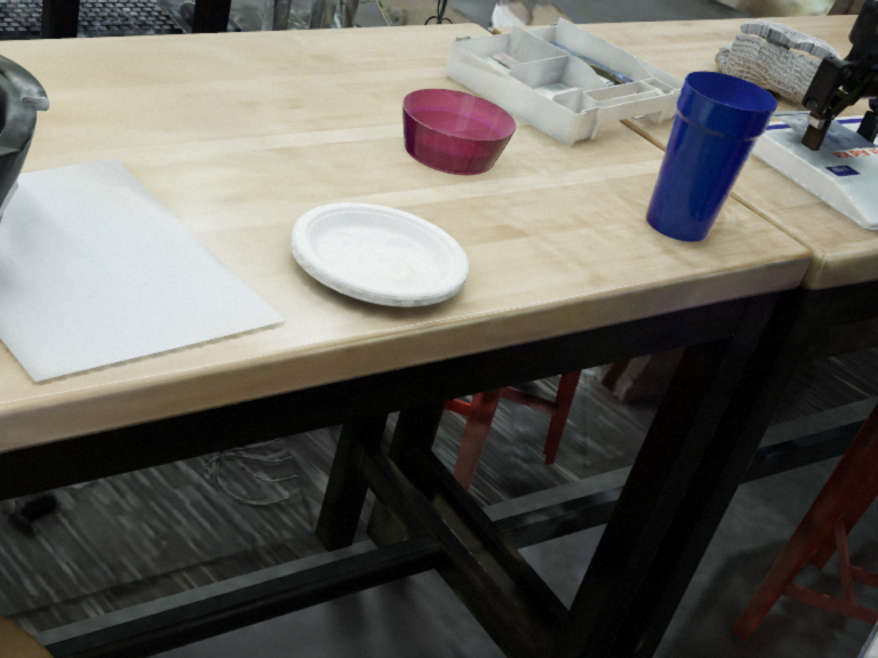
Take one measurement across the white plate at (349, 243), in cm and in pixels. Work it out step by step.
Physical size ~ 15.3 cm
Opposite edges: (291, 232), (467, 276)
Size in the image = sqrt((467 - 291)**2 + (276 - 232)**2) = 181 px
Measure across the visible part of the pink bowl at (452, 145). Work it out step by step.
Physical size ~ 10.8 cm
Opposite edges: (402, 119), (506, 145)
Size in the image = sqrt((506 - 402)**2 + (145 - 119)**2) = 107 px
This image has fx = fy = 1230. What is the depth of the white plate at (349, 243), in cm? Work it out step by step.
Depth = focal length * physical size / size in the image = 1230 * 15.3 / 181 = 104.0 cm
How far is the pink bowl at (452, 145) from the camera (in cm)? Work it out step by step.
Depth = focal length * physical size / size in the image = 1230 * 10.8 / 107 = 124.1 cm
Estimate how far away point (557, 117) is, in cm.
135.8
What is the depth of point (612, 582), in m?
1.497
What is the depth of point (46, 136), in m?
1.166
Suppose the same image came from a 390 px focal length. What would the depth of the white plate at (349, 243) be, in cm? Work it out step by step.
Depth = focal length * physical size / size in the image = 390 * 15.3 / 181 = 33.0 cm
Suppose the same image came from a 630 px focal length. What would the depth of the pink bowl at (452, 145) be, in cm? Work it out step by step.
Depth = focal length * physical size / size in the image = 630 * 10.8 / 107 = 63.6 cm
